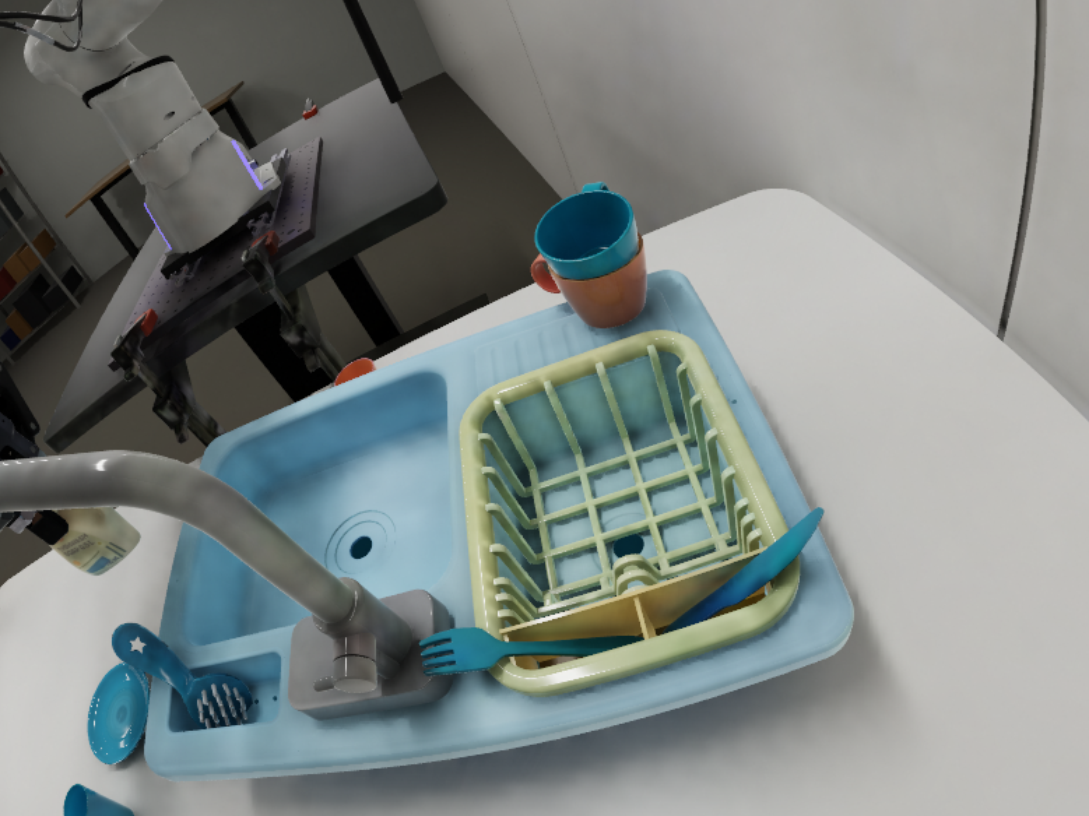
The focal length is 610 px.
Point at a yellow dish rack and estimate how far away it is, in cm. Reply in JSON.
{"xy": [642, 615], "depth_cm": 24.0}
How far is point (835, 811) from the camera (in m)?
0.24
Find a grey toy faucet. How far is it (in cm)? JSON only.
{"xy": [358, 660], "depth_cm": 21.2}
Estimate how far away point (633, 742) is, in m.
0.30
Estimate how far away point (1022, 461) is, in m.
0.33
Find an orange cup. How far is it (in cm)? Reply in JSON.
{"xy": [597, 294], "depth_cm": 33.5}
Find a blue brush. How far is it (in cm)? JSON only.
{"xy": [210, 693], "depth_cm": 28.4}
